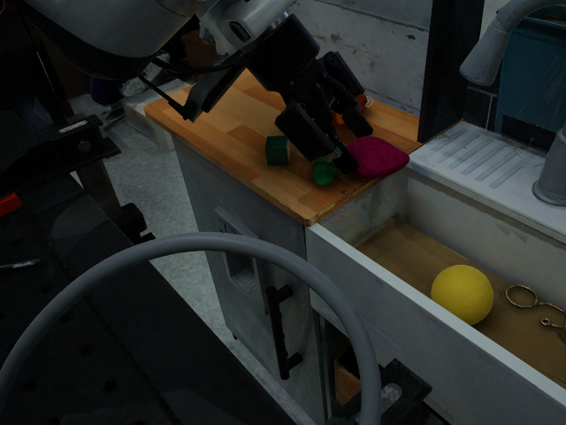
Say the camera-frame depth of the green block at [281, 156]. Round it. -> 62 centimetres.
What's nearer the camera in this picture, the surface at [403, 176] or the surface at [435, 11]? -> The surface at [435, 11].
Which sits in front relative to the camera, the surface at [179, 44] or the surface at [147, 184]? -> The surface at [147, 184].
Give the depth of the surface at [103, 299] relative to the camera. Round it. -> 26 centimetres.
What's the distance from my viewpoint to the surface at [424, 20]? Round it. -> 60 centimetres.
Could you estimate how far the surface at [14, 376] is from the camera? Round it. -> 14 centimetres.
